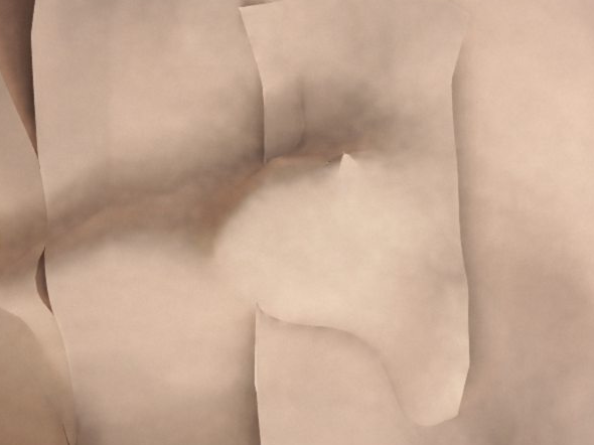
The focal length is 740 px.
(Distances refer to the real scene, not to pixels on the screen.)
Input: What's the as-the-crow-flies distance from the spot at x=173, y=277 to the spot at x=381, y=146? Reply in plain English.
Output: Estimated: 30 millimeters.
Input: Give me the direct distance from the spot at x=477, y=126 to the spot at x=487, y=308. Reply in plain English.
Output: It's about 22 millimeters.
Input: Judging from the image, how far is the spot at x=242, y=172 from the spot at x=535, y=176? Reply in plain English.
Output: ~36 millimeters
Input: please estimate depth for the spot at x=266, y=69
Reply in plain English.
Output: Somewhere near 83 millimeters.
